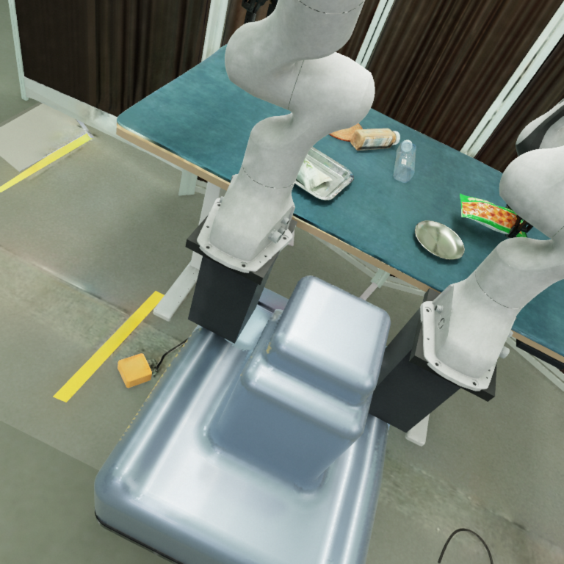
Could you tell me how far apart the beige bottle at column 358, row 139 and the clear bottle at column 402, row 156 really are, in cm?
I'd say 13.7 centimetres.
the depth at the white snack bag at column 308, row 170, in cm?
It's roughly 115.5 centimetres from the lens.
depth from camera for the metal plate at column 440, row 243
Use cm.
About 118.6 centimetres.
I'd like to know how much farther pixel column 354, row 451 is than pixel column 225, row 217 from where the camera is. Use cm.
Depth difference is 24.7 centimetres.
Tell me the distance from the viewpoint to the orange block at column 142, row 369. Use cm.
Estimated at 147.6 centimetres.
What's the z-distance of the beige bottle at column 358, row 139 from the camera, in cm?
It's about 135.5 centimetres away.
